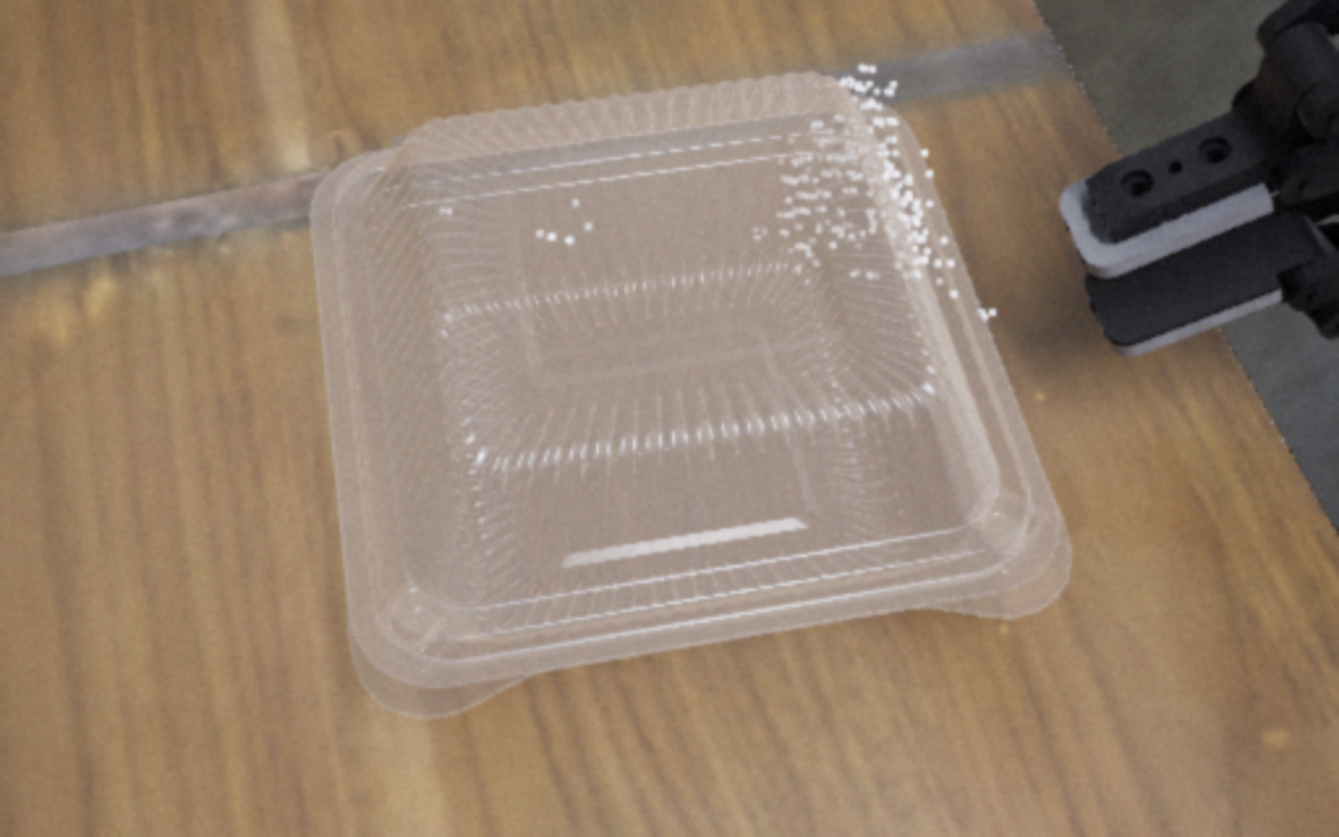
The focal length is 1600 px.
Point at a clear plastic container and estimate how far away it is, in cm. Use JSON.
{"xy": [526, 464], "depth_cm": 29.7}
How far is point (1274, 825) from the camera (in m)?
0.33
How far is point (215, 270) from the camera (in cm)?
40.9
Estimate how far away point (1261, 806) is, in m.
0.34
